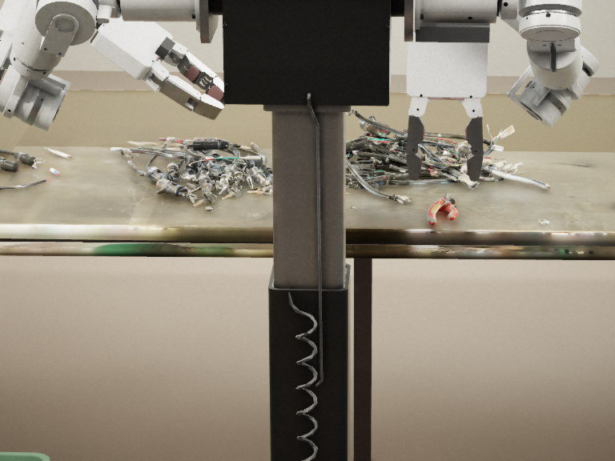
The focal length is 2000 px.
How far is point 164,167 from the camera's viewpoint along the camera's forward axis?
423.2 cm

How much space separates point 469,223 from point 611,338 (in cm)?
162.8

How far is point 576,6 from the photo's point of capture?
11.084 feet

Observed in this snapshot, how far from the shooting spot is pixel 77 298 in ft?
18.709

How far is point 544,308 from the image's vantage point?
18.386ft

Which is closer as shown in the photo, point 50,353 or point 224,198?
point 224,198

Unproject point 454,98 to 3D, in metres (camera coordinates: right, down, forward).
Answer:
(0.283, -0.256, 3.863)

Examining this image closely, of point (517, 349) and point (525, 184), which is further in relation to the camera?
point (517, 349)

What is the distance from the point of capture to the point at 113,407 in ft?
16.364

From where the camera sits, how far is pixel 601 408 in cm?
496.5

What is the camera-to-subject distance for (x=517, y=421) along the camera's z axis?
4.897m

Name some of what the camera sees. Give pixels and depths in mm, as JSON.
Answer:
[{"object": "black switch", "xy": [169, 186], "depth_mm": 4038}, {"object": "pliers", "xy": [443, 203], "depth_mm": 3931}]

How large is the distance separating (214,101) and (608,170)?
85.6 centimetres

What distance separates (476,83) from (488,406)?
1.347 meters

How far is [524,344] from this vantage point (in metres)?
5.358

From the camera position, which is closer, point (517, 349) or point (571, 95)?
point (571, 95)

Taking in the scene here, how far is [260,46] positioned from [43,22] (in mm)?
371

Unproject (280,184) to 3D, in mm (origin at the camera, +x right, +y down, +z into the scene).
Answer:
(-47, -80, 3492)
